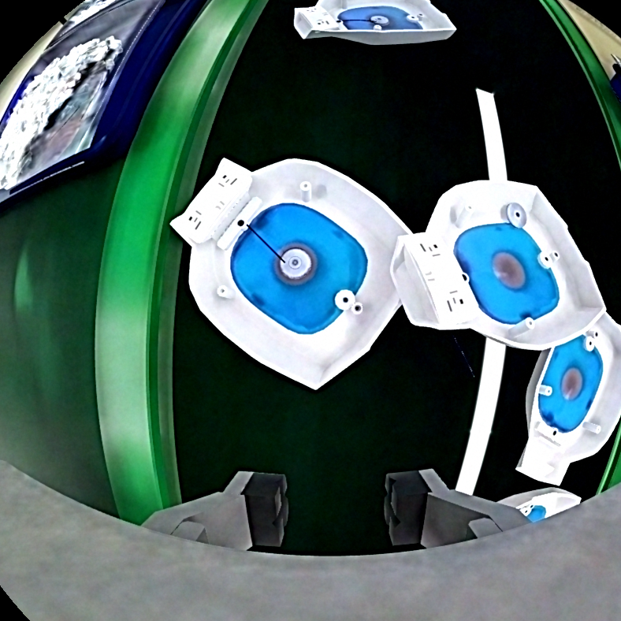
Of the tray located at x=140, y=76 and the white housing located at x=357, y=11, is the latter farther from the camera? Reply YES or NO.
YES
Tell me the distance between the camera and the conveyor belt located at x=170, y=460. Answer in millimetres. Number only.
152
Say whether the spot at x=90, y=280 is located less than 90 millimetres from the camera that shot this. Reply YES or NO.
NO
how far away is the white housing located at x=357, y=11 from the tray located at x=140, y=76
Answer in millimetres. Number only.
179
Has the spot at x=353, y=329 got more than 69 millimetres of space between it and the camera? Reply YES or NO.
YES
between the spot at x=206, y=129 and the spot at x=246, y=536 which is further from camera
spot at x=206, y=129
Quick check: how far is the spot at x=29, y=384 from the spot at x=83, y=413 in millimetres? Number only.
84
